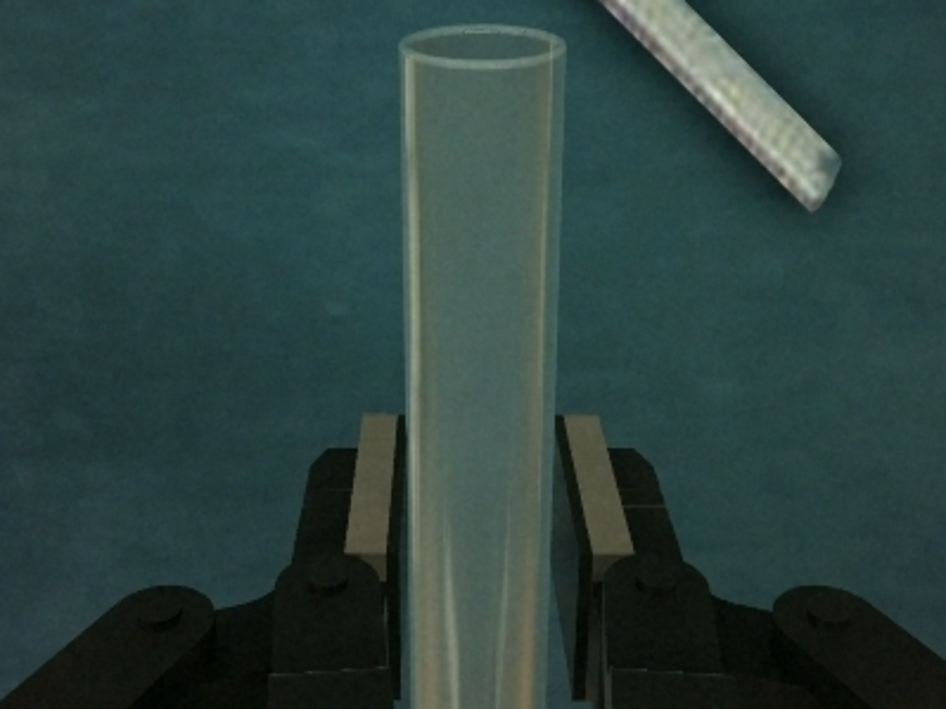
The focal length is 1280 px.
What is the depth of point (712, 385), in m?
0.332
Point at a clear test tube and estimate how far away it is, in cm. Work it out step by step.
Pixel: (484, 276)
Edge pixels: (406, 366), (557, 366)
Size in pixels = 557 - 406 = 151 px
True size ≈ 2.0 cm
Distance = focal length × true size / size in pixels = 1280 × 2.0 / 151 = 17.0 cm
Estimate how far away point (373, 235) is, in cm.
34.5
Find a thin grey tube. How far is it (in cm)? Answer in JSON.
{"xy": [783, 126], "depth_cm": 30.3}
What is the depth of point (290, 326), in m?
0.355
